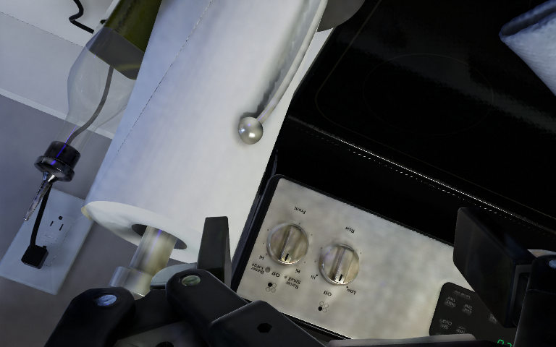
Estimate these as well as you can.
farther target (the spot at pixel (334, 16), the spot at pixel (22, 9)) ... the spot at pixel (22, 9)
farther target (the spot at pixel (288, 263), the spot at pixel (144, 96)) ... the spot at pixel (288, 263)
farther target (the spot at pixel (260, 84), the spot at pixel (56, 207)) ... the spot at pixel (56, 207)
true distance the spot at pixel (56, 207) to the spot at pixel (288, 263) ... 31 centimetres
the spot at pixel (144, 96) ↔ the spot at pixel (22, 9) distance ... 45 centimetres
viewer distance to the spot at pixel (277, 315) ... 9 centimetres
